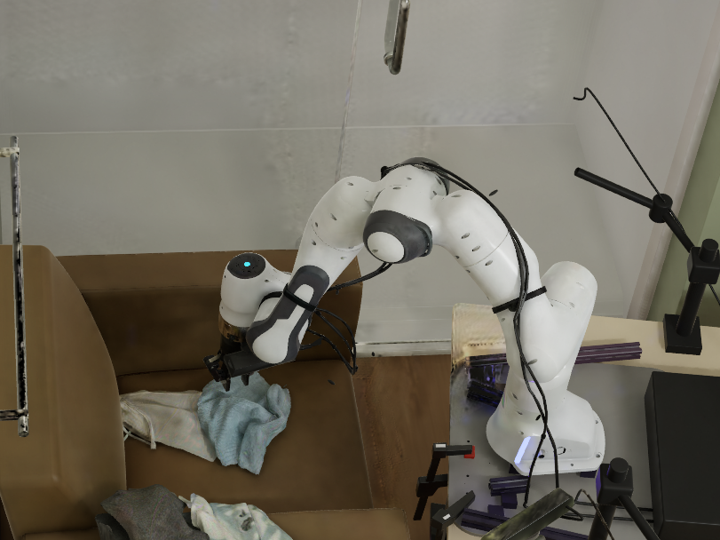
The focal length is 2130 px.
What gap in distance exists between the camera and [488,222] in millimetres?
3627

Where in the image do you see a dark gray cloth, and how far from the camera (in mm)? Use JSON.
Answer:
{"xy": [143, 520], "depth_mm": 3765}

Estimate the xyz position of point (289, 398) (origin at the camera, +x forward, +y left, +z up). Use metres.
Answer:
(4.376, 0.144, -0.264)

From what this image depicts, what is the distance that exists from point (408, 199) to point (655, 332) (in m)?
0.836

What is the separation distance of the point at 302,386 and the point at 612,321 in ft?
2.161

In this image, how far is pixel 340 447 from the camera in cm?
432.7

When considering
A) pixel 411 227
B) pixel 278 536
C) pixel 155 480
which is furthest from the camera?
pixel 155 480

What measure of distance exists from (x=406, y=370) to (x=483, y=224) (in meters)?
1.525

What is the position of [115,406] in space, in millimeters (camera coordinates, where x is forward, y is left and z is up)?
(4149, 476, -266)

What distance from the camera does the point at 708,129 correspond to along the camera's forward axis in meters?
4.656

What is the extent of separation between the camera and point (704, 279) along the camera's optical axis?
4087mm

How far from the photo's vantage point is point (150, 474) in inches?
167.18

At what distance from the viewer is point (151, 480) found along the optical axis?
4238mm

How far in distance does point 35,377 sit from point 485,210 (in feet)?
2.931

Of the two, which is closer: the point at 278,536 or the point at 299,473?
the point at 278,536

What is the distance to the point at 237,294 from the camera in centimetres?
393.8

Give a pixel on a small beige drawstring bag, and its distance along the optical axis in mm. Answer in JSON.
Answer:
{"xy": [175, 414], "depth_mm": 4289}

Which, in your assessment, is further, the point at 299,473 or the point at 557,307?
the point at 299,473

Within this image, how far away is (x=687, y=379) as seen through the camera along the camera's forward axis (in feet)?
13.349
